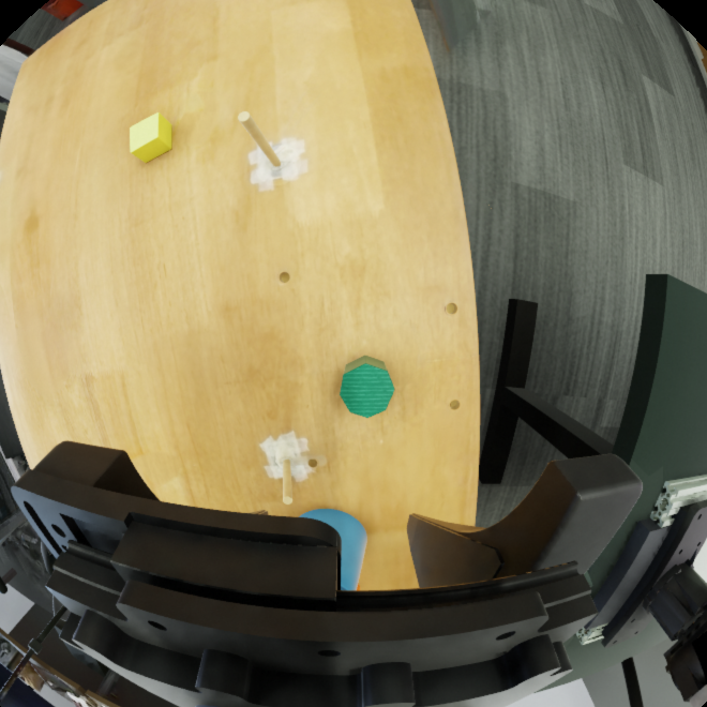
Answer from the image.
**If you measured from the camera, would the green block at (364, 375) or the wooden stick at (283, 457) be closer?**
The green block.

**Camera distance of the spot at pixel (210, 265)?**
0.253 metres.

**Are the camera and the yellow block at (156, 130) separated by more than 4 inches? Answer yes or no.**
Yes.

